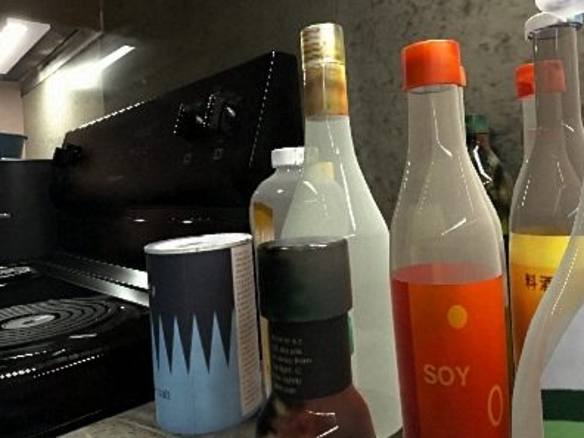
Operator: Calculate the distance from the dark sauce bottle @ (320,409) to the blue salt can @ (189,320). Reply in plain English.
Robot: Estimated: 8.6 inches.
Operator: Which is farther from the spot the photo was taken from, the dark sauce bottle @ (320,409) or the blue salt can @ (189,320)? Reply in plain English.
Robot: The blue salt can.
Operator: Nearer to camera: point (241,412), or point (319,362)? Reply in plain English.
Robot: It looks like point (319,362) is nearer.
Operator: How far does the camera sit from point (111,431)? Reply in plain English.
Robot: 15.5 inches from the camera.
Operator: Distance of point (395,42) from the lens? Reply in plain English.
Robot: Maybe 19.9 inches.
